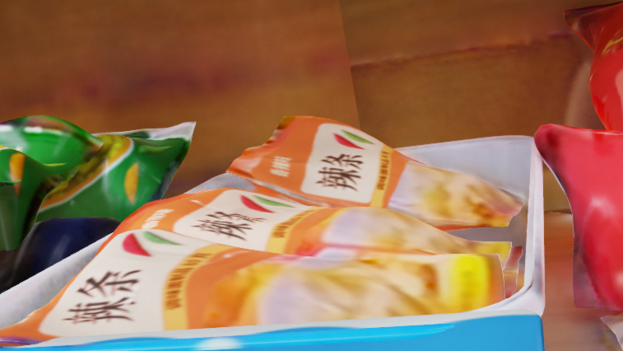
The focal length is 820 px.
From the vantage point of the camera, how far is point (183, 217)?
36.6 centimetres

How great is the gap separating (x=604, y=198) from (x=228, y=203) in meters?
0.186

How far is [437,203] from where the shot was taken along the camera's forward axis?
0.429m

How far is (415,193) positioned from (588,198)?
0.289 feet

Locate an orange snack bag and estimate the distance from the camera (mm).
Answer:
(321, 158), 478 mm

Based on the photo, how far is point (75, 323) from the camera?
0.888 feet

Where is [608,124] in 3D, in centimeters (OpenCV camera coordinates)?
(16.9, -2.9, 46.5)

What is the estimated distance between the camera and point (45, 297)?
0.352 m

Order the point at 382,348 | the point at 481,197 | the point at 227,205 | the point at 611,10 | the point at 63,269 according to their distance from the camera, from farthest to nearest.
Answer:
the point at 611,10 > the point at 481,197 > the point at 227,205 > the point at 63,269 > the point at 382,348

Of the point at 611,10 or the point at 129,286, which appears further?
the point at 611,10

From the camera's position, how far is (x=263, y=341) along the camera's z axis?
23.0cm

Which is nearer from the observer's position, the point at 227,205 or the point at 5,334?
the point at 5,334

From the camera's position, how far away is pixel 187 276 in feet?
0.968

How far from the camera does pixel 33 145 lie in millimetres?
518

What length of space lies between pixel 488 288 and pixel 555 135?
141mm

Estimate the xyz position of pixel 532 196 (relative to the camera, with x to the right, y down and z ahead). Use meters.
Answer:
(0.093, 0.009, 0.345)

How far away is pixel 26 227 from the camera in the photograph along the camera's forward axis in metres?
0.438

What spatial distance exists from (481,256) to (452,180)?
130 mm
